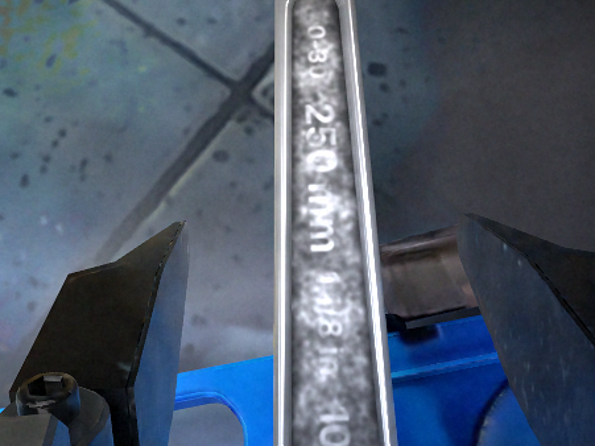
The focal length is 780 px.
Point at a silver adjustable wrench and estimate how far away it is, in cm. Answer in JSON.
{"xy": [334, 203], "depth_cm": 17.8}
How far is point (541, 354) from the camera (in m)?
0.096
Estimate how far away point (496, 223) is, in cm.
12.2
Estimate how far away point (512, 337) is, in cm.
10.7
